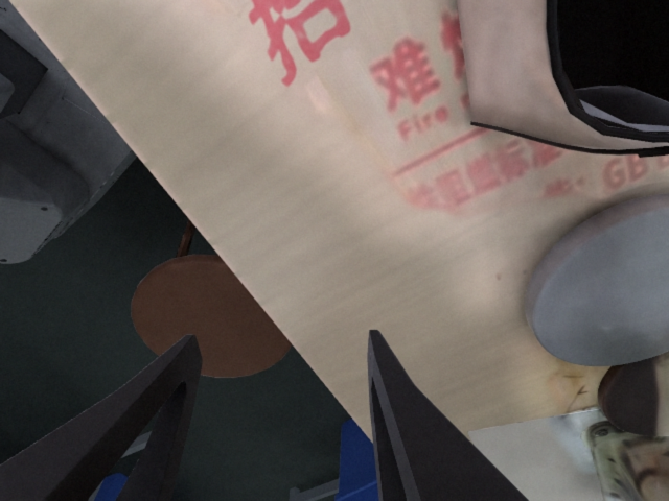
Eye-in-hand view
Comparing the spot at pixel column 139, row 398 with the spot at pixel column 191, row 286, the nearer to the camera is the spot at pixel column 139, row 398.
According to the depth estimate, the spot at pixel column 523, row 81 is 7.7 in from the camera.
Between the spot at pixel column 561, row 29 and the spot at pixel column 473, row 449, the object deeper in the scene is the spot at pixel column 561, row 29.
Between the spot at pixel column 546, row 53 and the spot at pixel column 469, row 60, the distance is 4.6 in.
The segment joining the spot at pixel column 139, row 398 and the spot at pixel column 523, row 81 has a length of 8.4 in.
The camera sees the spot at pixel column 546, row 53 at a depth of 5.5 in.
